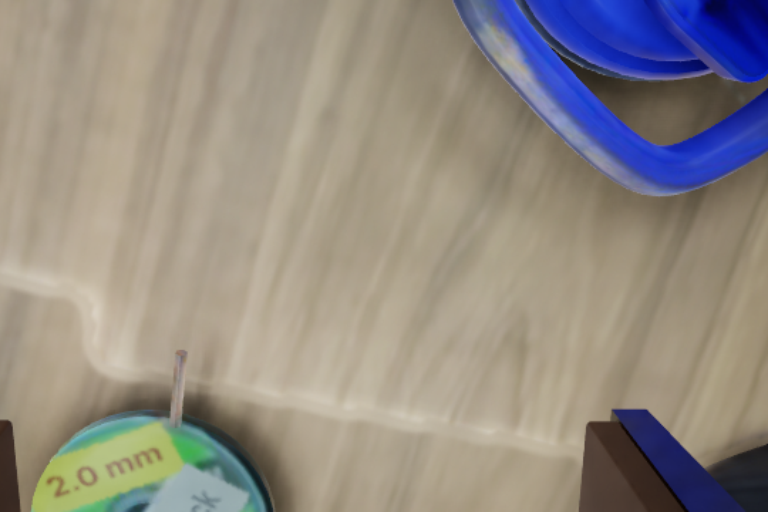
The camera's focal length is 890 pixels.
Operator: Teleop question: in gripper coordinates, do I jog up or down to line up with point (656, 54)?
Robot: Shift up.
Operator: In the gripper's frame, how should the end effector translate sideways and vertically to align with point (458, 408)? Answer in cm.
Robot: Shift 3.1 cm right and 2.8 cm down.
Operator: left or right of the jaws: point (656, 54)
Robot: I'm going with right.
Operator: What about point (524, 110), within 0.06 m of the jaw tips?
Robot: No.
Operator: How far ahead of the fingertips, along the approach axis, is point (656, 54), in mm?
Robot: 60 mm or so.
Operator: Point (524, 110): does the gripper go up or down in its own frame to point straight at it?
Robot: The gripper should go up.
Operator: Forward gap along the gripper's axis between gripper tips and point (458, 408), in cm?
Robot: 7.9 cm from the fingertips.
